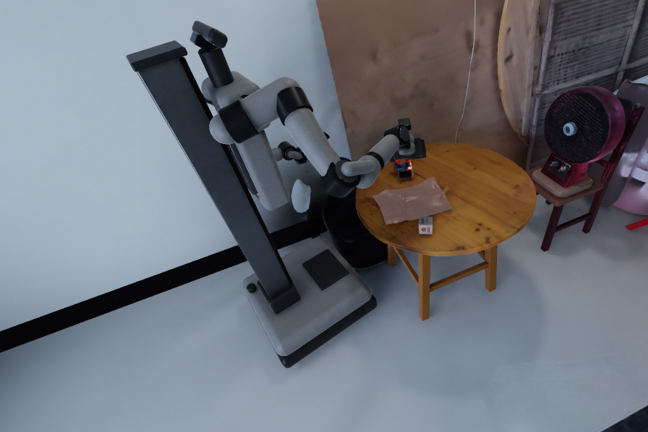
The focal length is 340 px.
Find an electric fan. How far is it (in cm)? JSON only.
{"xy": [587, 133], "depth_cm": 132.1}
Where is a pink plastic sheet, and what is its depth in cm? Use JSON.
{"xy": [429, 190], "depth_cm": 130.5}
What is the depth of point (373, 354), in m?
1.463
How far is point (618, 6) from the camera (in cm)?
156.8
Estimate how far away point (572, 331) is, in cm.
140.0
